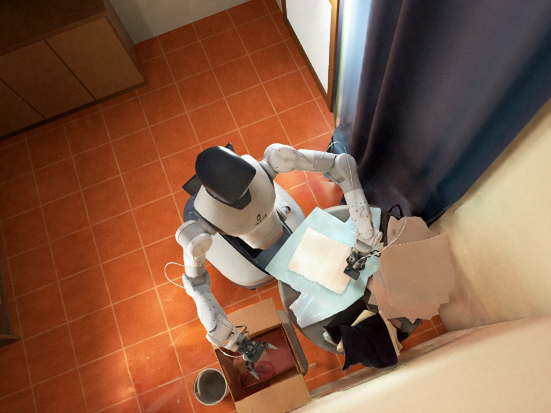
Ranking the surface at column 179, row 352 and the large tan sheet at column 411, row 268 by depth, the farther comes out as the surface at column 179, row 352.
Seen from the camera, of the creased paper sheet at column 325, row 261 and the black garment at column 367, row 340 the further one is the creased paper sheet.
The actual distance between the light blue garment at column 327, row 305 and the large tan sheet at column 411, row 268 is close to 1.4 feet.
